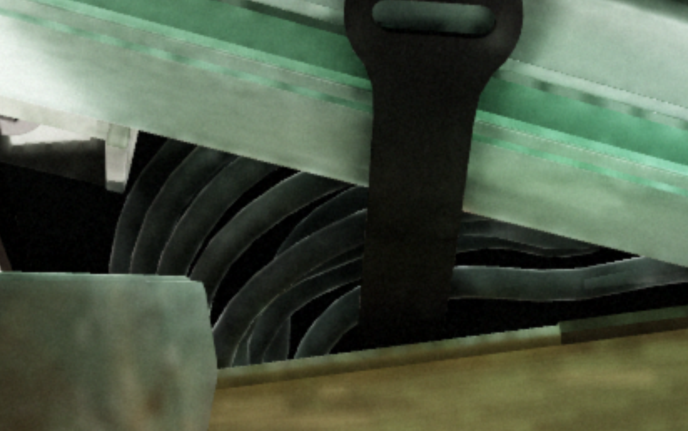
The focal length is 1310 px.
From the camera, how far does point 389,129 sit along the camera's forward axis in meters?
0.164

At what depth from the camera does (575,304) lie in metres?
0.239

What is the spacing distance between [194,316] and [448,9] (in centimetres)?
6.0

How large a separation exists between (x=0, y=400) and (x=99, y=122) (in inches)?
4.21

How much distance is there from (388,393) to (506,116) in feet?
0.136

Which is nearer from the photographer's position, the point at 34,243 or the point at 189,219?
the point at 189,219

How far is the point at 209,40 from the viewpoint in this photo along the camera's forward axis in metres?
0.162

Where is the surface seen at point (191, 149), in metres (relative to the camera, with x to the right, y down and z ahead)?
(-0.025, -0.011, 0.214)

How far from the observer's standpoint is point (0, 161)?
0.719ft

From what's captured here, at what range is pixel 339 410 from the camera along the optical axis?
0.179m

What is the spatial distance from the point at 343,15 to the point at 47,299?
0.089 meters

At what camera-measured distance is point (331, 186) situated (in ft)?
0.652

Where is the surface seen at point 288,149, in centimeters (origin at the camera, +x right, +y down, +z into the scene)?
(-0.7, -0.8, 17.0)

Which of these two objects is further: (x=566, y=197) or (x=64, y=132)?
(x=64, y=132)

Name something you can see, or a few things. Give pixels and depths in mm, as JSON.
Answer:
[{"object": "black cable strap", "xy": [416, 112], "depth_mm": 163}]

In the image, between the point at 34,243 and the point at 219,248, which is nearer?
the point at 219,248

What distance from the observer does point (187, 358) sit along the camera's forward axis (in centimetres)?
10.9

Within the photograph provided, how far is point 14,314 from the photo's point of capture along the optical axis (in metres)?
0.070
